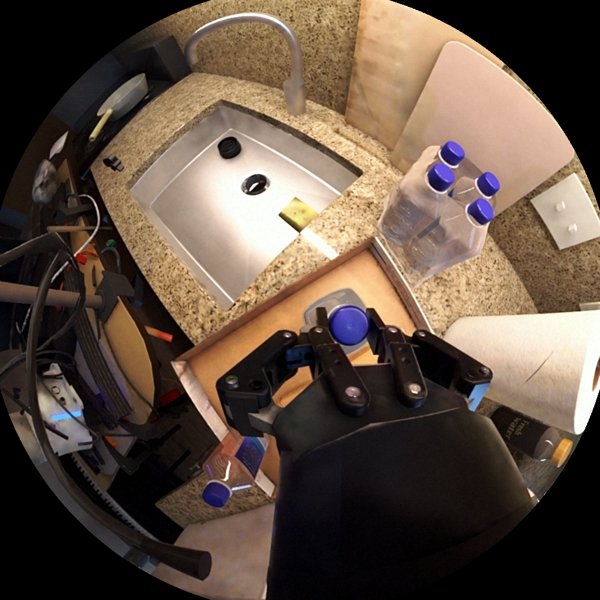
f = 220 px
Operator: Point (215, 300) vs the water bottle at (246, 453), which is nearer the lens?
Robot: It looks like the water bottle at (246, 453) is nearer.
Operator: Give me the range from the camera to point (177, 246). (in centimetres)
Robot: That's 48.7 cm.
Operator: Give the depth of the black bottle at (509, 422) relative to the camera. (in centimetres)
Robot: 24.1 cm, roughly.
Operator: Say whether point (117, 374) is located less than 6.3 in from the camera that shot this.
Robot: no
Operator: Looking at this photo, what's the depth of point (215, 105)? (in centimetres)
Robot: About 42.6 cm.
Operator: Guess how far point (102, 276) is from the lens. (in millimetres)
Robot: Its depth is about 325 mm.
